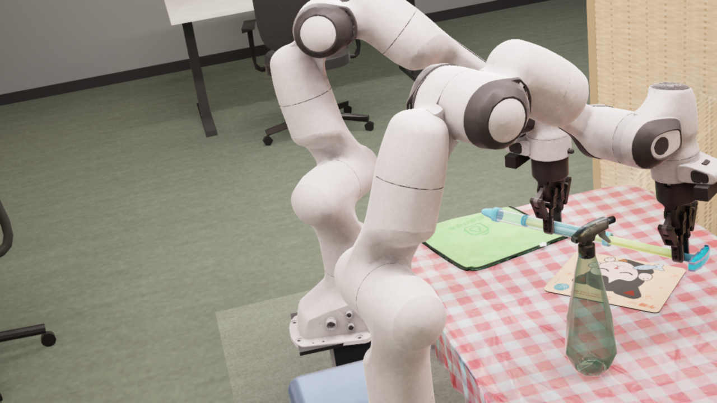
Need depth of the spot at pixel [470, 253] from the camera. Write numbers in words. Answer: Two hundred thirty-two centimetres.
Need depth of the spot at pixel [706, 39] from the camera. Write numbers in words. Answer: Two hundred sixty-five centimetres.
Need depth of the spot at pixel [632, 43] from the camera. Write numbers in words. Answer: Two hundred eighty-seven centimetres.
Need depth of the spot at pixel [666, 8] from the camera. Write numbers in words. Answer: Two hundred seventy-two centimetres.
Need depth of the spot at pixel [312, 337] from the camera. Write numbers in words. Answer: Two hundred five centimetres.
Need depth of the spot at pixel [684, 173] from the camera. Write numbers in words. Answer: One hundred seventy-one centimetres.
